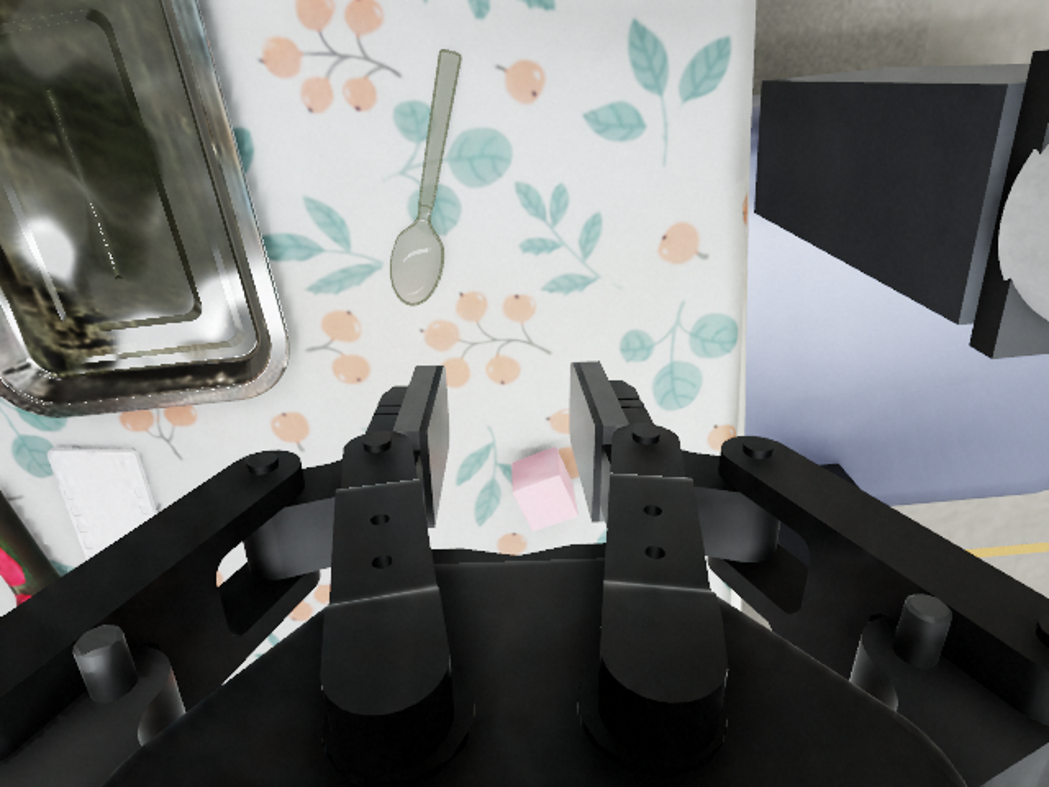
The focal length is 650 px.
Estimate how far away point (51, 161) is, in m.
0.360
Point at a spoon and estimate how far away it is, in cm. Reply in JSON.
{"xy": [417, 266], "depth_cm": 39.0}
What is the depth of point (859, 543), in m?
0.089
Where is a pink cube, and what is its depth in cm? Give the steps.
Position in the image: (541, 477)
Endpoints: (530, 455), (555, 522)
Apparent size = √((555 - 530)² + (522 - 455)²) = 72 px
Physical size ≈ 4.8 cm
Depth = focal length · physical size / apparent size = 650 · 4.8 / 72 = 43.3 cm
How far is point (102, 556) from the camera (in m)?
0.089
